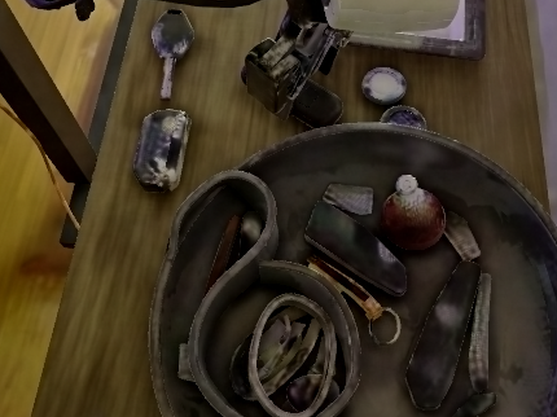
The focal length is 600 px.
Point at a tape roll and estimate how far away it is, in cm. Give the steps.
Position in the image: (277, 302)
Edge pixels: (250, 349), (333, 367)
Span in pixels = √((333 - 250)² + (367 - 349)²) = 85 px
Physical span ≈ 5.4 cm
Distance = focal length · physical span / span in pixels = 600 · 5.4 / 85 = 38.1 cm
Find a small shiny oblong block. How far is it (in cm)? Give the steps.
Position in the image: (170, 135)
Edge pixels: (151, 192), (169, 108)
Span in pixels = √((169 - 151)² + (192 - 108)²) = 86 px
Physical span ≈ 7.0 cm
Distance = focal length · physical span / span in pixels = 600 · 7.0 / 86 = 48.8 cm
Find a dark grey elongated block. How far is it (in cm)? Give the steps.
Position in the image: (434, 358)
Edge pixels: (416, 407), (474, 262)
Span in pixels = √((474 - 416)² + (407 - 262)²) = 156 px
Physical span ≈ 10.6 cm
Distance = focal length · physical span / span in pixels = 600 · 10.6 / 156 = 40.8 cm
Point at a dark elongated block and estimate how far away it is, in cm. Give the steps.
Position in the image: (372, 259)
Edge pixels: (310, 217), (406, 281)
Span in pixels = √((406 - 310)² + (281 - 217)²) = 115 px
Physical span ≈ 8.0 cm
Distance = focal length · physical span / span in pixels = 600 · 8.0 / 115 = 41.7 cm
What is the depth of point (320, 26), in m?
0.38
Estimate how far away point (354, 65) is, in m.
0.52
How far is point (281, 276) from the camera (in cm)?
40.9
